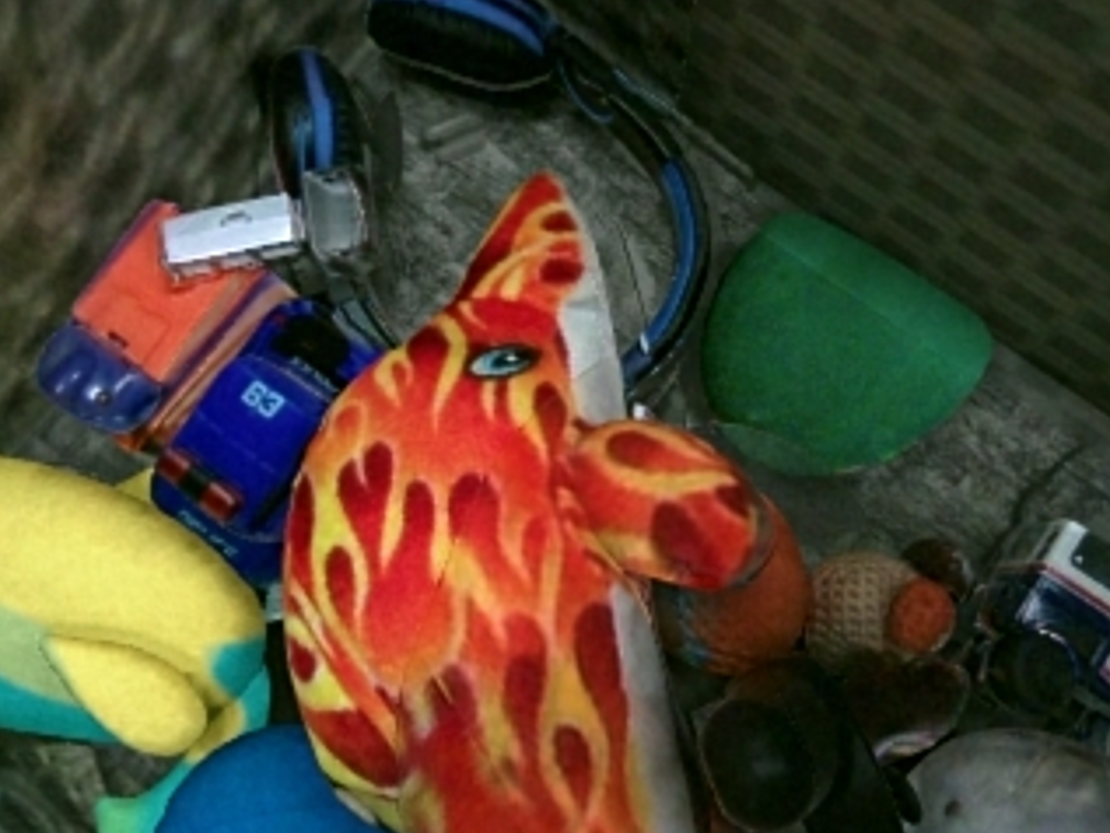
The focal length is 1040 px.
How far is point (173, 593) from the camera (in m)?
0.296
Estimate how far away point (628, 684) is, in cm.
27.1
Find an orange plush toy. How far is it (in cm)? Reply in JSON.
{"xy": [414, 526], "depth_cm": 26.1}
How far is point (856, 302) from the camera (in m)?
0.377
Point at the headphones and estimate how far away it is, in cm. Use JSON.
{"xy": [442, 19], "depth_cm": 35.4}
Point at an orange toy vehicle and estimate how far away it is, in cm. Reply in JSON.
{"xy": [148, 313], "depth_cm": 33.6}
